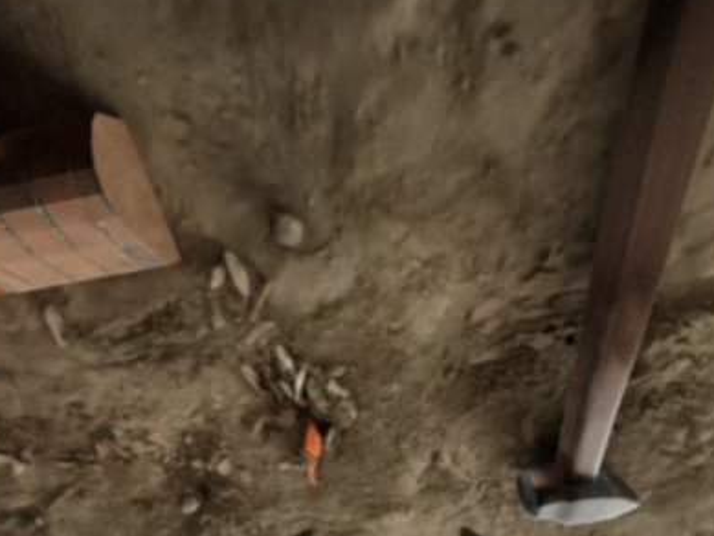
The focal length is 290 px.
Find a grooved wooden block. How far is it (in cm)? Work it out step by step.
Location: (0, 204)
Edge pixels: (21, 128), (50, 286)
Size in the image = sqrt((50 - 21)^2 + (286 - 128)^2) = 161 px
Real size: about 7.7 cm
Distance = focal length * real size / size in the image = 290 * 7.7 / 161 = 13.9 cm
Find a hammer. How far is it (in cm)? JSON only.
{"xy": [652, 173], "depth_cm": 13.0}
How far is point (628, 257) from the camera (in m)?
0.143
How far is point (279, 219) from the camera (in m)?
0.147
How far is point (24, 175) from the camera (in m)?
0.129
